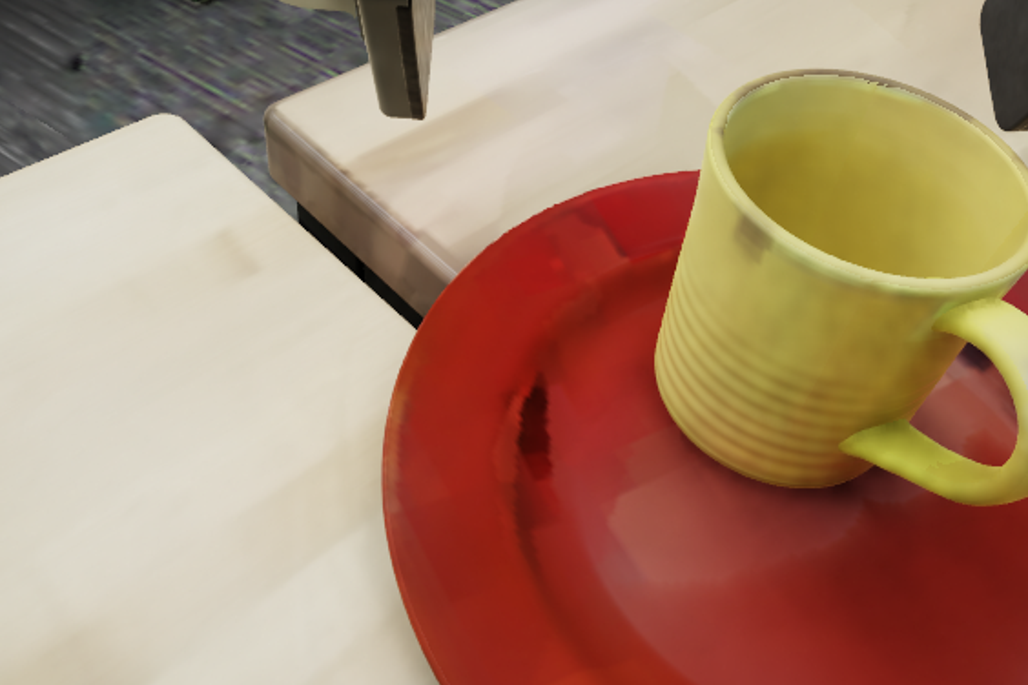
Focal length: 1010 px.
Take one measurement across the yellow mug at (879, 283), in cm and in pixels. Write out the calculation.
True size ≈ 11.8 cm
Edge pixels: (860, 473), (900, 82)
Size in pixels = sqrt((900 - 860)^2 + (473 - 82)^2) = 393 px
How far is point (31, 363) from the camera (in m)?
0.327
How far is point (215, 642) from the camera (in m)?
0.269
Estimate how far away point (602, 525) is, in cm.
29.7
